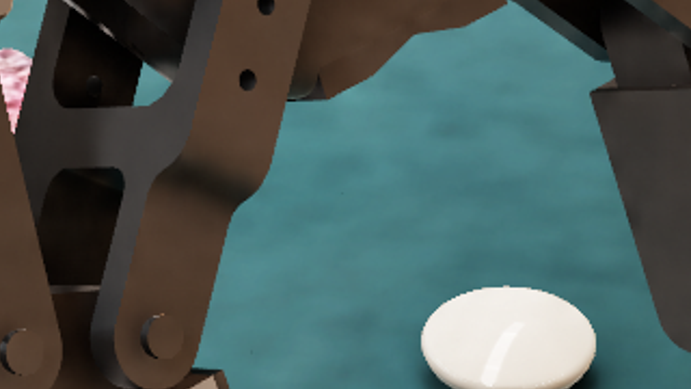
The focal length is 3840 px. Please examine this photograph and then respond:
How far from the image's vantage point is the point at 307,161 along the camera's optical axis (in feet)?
2.344

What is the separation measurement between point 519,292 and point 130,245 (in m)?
0.243

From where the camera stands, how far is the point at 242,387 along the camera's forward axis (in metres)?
0.657

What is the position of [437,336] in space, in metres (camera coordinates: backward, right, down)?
(-0.656, 0.016, 0.024)

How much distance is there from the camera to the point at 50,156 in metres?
0.445

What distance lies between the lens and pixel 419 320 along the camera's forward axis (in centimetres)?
67.3

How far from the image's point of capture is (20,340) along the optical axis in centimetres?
41.6

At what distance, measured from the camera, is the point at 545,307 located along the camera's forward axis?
0.660 m

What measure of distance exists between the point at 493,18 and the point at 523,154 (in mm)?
48

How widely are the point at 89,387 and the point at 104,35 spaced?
4.7cm

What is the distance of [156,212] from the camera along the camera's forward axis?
0.429m

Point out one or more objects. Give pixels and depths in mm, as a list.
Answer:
- small white disc (534, 351): 650 mm

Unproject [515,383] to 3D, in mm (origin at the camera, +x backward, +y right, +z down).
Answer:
(-646, 29, 32)

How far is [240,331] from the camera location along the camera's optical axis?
2.199ft
